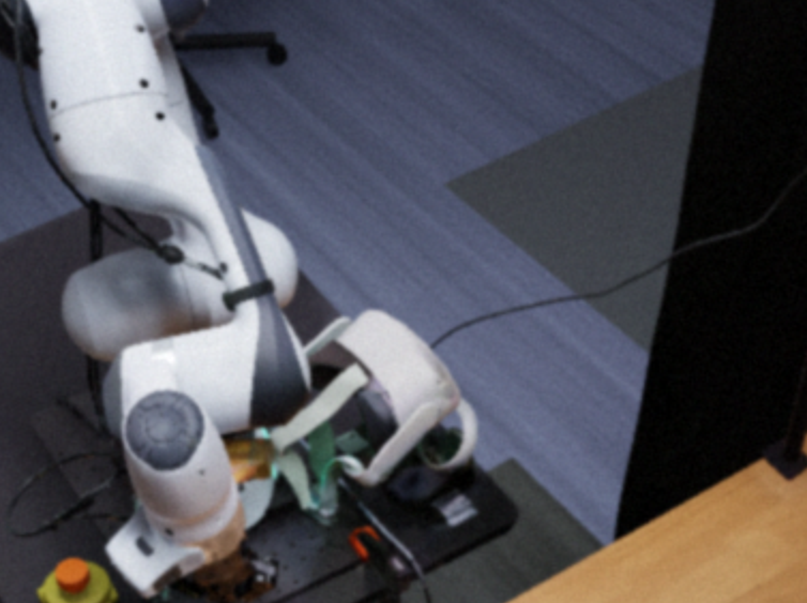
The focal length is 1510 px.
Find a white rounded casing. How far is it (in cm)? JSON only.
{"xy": [373, 353], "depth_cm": 176.0}
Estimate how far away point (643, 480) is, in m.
2.27
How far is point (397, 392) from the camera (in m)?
1.73
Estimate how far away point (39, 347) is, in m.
2.16
